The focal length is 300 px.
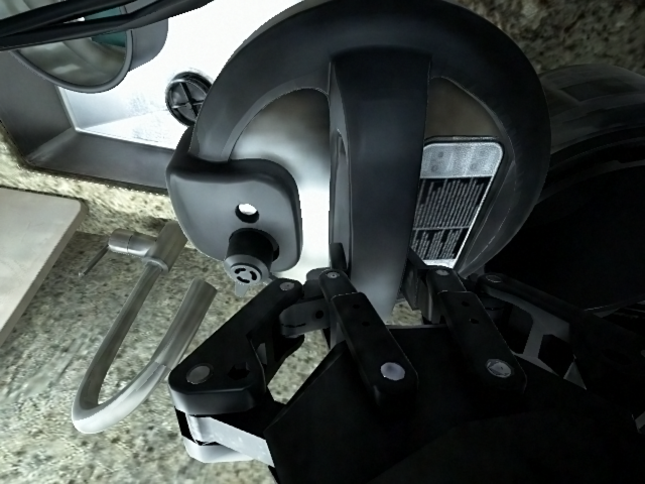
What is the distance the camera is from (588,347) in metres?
0.085

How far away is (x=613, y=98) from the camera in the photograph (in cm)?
24.7

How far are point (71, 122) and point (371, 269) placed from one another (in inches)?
29.60

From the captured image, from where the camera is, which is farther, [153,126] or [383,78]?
[153,126]

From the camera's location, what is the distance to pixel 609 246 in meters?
0.371

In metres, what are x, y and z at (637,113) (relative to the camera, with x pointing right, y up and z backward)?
(0.246, 0.100, -0.235)

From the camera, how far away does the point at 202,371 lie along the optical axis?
0.077 m

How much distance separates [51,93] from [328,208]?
26.75 inches

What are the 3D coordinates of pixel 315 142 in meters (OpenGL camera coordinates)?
(-0.003, 0.050, -0.153)

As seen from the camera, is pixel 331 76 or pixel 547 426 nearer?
pixel 547 426

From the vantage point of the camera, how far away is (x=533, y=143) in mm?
155

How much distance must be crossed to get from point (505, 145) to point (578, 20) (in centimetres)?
31.9

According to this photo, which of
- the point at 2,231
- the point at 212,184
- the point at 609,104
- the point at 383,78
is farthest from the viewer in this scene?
the point at 2,231

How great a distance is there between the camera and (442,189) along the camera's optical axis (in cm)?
17.1

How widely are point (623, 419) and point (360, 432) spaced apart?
0.058 meters

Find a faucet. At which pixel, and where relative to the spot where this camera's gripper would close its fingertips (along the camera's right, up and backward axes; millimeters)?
[171, 239], offset (-296, 13, -369)

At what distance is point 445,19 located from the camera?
0.124 meters

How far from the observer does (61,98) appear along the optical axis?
0.577 metres
